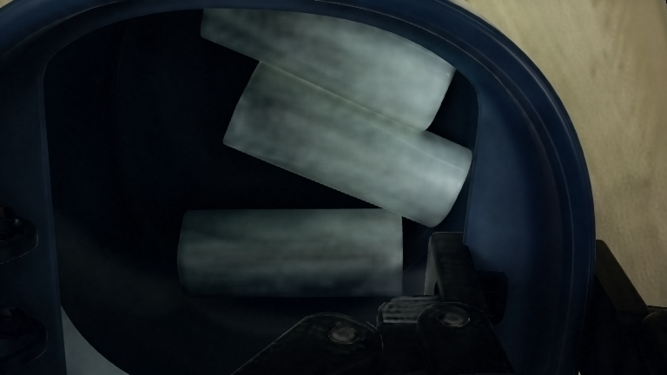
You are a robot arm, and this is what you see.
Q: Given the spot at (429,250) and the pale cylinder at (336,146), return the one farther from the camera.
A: The pale cylinder at (336,146) is the farther one.
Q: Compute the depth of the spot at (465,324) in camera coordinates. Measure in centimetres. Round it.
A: Depth: 12 centimetres.
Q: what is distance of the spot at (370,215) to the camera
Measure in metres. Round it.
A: I'd say 0.27 metres.
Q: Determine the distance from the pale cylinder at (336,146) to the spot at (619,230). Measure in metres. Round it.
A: My estimate is 0.12 metres.
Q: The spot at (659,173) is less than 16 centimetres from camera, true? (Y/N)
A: N.
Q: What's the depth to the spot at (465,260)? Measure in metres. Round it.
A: That's 0.15 metres.
